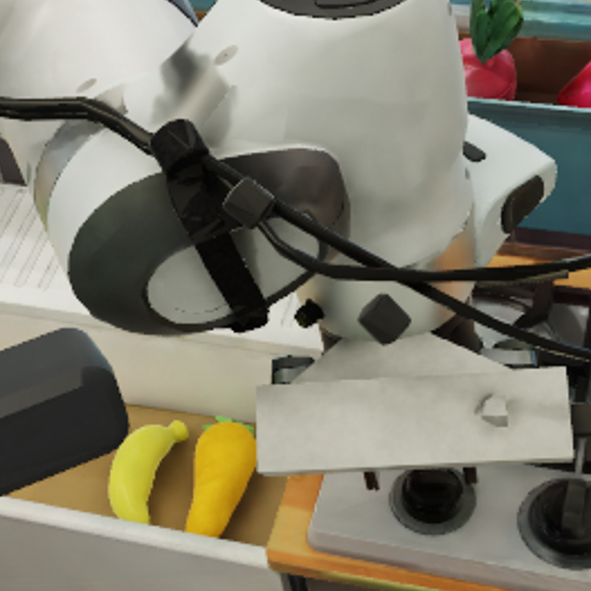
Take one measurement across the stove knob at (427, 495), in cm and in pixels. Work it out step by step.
Physical span ≈ 3.7 cm
Edge pixels: (400, 495), (464, 495)
Span in the image = 464 - 400 = 64 px
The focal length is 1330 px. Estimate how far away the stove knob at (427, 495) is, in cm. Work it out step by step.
Depth = focal length * physical span / span in the image = 1330 * 3.7 / 64 = 76.9 cm
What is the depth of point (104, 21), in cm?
53.5
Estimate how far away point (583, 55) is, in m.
0.839
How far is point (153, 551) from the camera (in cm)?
81.9
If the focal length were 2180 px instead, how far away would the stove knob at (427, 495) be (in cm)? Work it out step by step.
Depth = focal length * physical span / span in the image = 2180 * 3.7 / 64 = 126.0 cm
